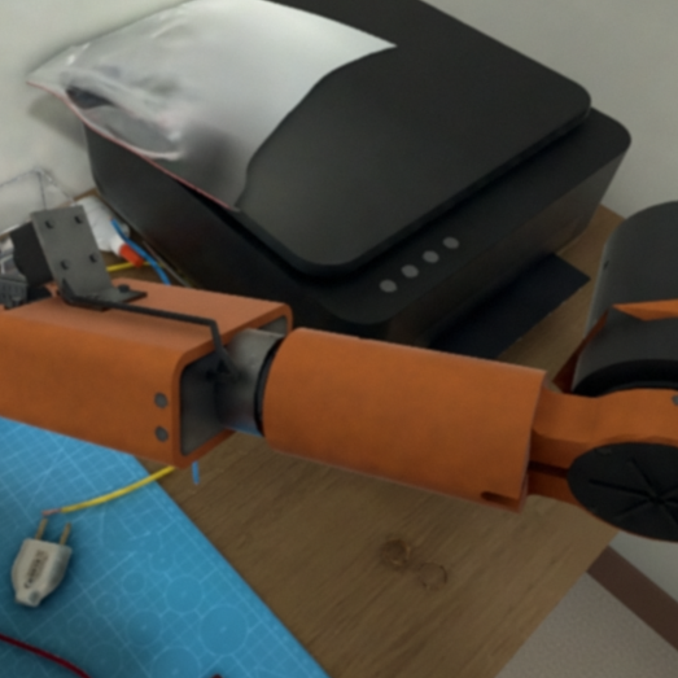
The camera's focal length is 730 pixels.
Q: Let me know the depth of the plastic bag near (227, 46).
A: ~674 millimeters
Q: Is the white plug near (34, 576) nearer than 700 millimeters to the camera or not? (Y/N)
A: Y
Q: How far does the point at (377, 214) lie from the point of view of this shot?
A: ~564 millimeters
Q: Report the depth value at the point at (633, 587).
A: ~1304 millimeters
